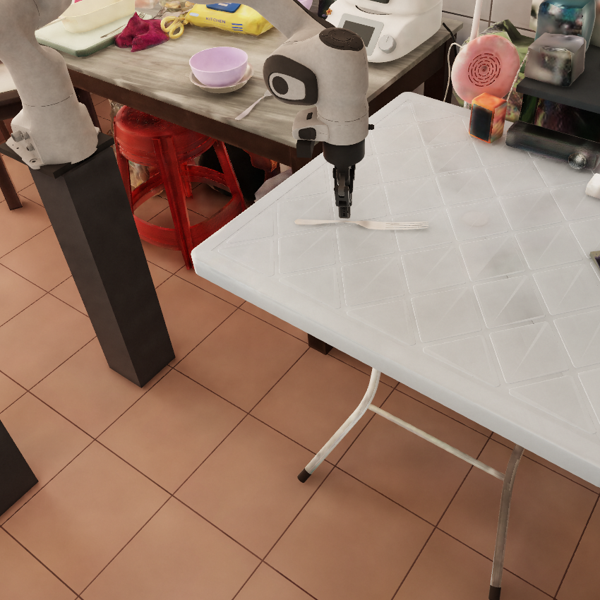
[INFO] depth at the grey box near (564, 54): 1.43 m
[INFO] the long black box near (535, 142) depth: 1.43 m
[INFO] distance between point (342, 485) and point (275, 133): 0.90 m
